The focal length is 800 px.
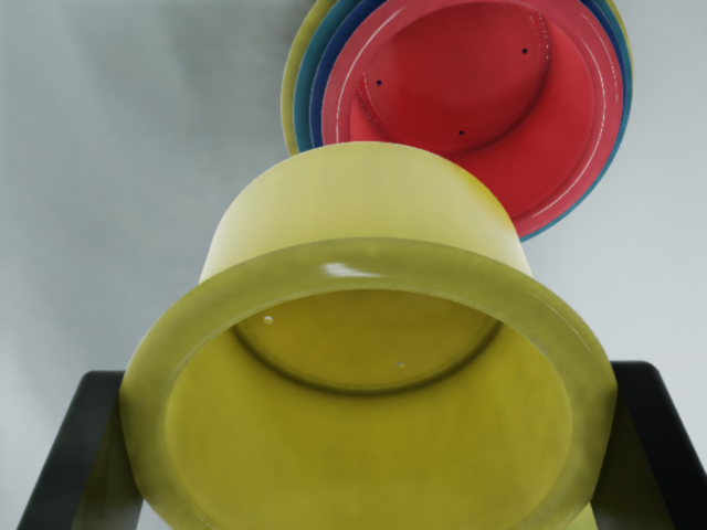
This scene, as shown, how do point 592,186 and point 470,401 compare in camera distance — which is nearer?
point 470,401

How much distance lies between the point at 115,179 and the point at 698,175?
0.621 feet

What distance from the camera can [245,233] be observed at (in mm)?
108

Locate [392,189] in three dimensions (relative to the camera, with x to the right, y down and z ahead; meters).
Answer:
(0.005, -0.010, 0.107)

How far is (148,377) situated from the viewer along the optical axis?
9.5cm

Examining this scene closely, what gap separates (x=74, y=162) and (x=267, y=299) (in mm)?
185

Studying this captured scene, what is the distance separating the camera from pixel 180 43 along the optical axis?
0.231 metres

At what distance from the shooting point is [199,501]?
0.369 feet

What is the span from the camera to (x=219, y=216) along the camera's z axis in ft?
0.869

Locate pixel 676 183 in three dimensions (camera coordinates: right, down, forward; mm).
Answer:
(106, -27, 263)

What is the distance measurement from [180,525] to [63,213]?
17.5 cm

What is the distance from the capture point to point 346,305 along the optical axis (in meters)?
0.135

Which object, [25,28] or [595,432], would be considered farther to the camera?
[25,28]

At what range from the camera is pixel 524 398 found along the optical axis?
124mm

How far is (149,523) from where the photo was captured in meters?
0.353

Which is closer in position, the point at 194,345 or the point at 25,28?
the point at 194,345

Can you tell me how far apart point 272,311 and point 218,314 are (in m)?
0.046
